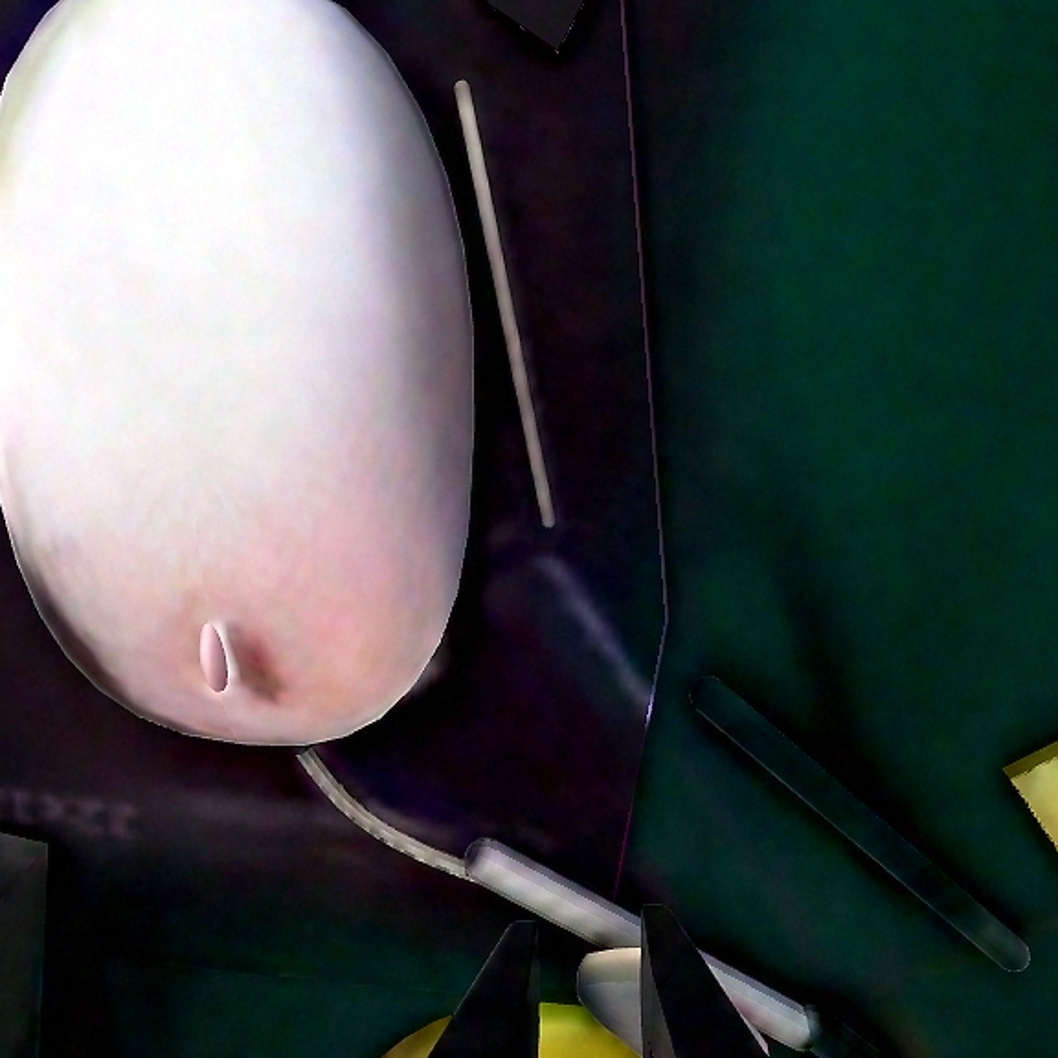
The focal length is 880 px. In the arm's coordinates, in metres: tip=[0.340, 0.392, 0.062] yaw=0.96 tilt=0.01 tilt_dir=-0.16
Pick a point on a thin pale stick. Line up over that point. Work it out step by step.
Thin pale stick: pixel (495, 263)
Where the gripper would land: (587, 707)
Gap right in the image: about -0.013 m
Gap up in the image: about 0.078 m
Image right, in the arm's axes = (cos(yaw), sin(yaw)) = (cos(0.96), sin(0.96)) = (0.574, 0.819)
Image up, in the arm's axes = (-sin(yaw), cos(yaw)) = (-0.819, 0.574)
Move = gap right * image right + gap up * image up = -0.013 * (0.574, 0.819) + 0.078 * (-0.819, 0.574) = (-0.071, 0.034) m
Goal = tip + move = (0.340, 0.392) + (-0.071, 0.034) = (0.269, 0.426) m
Length of the move = sqrt((-0.071)^2 + 0.034^2) = 0.079 m
Lined up already (within 0.02 m)? 0.079 >= 0.02, so no
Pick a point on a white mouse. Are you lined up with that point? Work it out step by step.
White mouse: pixel (226, 506)
Where the gripper would land: (587, 707)
Gap right in the image: about -0.049 m
Gap up in the image: about 0.047 m
Image right, in the arm's axes = (cos(yaw), sin(yaw)) = (cos(0.96), sin(0.96)) = (0.574, 0.819)
Image up, in the arm's axes = (-sin(yaw), cos(yaw)) = (-0.819, 0.574)
Move = gap right * image right + gap up * image up = -0.049 * (0.574, 0.819) + 0.047 * (-0.819, 0.574) = (-0.067, -0.013) m
Goal = tip + move = (0.340, 0.392) + (-0.067, -0.013) = (0.273, 0.379) m
Length of the move = sqrt((-0.067)^2 + (-0.013)^2) = 0.068 m
Lined up (within 0.02 m)? 0.068 >= 0.02, so no
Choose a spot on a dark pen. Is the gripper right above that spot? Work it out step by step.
Dark pen: pixel (1007, 957)
Where the gripper would land: (587, 707)
Gap right in the image: about 0.083 m
Gap up in the image: about -0.054 m
Image right, in the arm's axes = (cos(yaw), sin(yaw)) = (cos(0.96), sin(0.96)) = (0.574, 0.819)
Image up, in the arm's axes = (-sin(yaw), cos(yaw)) = (-0.819, 0.574)
Move = gap right * image right + gap up * image up = 0.083 * (0.574, 0.819) + (-0.054) * (-0.819, 0.574) = (0.092, 0.037) m
Goal = tip + move = (0.340, 0.392) + (0.092, 0.037) = (0.432, 0.429) m
Length of the move = sqrt(0.092^2 + 0.037^2) = 0.099 m
Lined up (within 0.02 m)? 0.099 >= 0.02, so no
